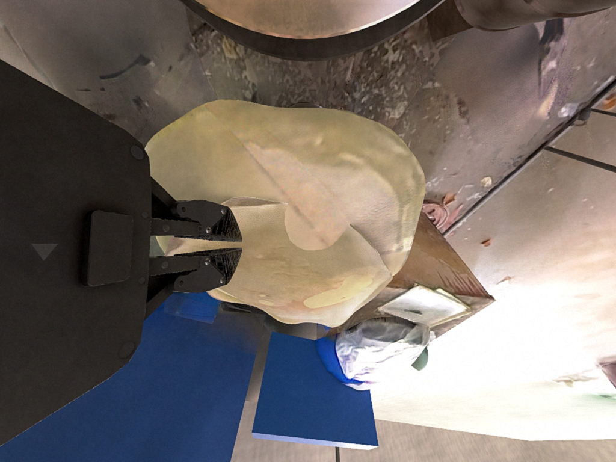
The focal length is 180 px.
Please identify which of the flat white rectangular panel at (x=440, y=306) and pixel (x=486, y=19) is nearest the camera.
pixel (x=486, y=19)
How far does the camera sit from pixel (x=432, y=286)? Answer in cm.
around 63.6 centimetres
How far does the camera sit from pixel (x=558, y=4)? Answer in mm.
around 318 millimetres
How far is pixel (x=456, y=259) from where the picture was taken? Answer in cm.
around 78.4 centimetres
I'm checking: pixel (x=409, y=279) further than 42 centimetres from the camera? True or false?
true
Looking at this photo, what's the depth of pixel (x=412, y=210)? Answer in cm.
around 24.6 centimetres
